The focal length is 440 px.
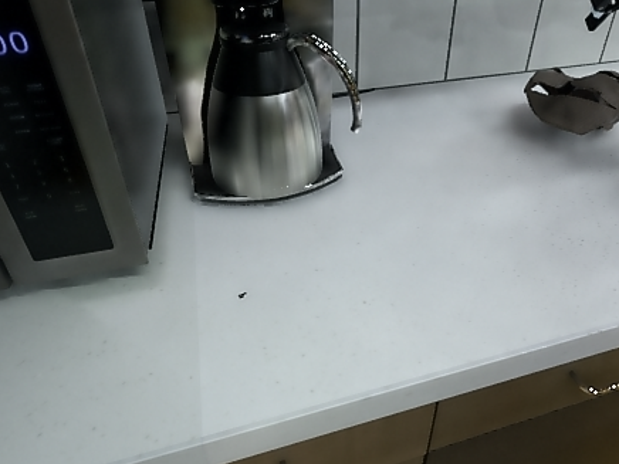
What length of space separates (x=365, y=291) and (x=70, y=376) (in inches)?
10.65

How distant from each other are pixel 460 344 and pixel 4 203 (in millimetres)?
424

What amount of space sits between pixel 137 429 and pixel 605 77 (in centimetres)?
75.6

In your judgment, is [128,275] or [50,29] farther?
[128,275]

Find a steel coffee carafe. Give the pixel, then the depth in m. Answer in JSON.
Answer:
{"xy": [250, 111], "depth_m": 0.505}

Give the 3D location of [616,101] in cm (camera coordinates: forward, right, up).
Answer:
(62.3, 46.3, 19.6)

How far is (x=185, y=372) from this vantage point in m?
0.400

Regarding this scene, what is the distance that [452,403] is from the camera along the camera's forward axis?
0.485m

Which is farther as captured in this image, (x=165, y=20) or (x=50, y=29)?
(x=165, y=20)

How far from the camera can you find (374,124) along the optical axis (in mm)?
760

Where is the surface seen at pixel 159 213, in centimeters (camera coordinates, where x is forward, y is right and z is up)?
(57.8, -18.9, 2.7)

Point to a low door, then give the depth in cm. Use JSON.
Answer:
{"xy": [550, 457], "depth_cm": 65.3}

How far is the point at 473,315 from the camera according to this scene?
42.9 cm

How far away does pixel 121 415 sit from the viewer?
1.227 ft

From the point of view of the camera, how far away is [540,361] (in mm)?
412

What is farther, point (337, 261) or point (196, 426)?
point (337, 261)

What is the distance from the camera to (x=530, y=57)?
3.012ft

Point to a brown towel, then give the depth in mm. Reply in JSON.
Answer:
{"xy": [605, 92], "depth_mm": 622}

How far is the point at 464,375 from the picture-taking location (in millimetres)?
393

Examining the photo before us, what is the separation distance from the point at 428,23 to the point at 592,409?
0.692 m
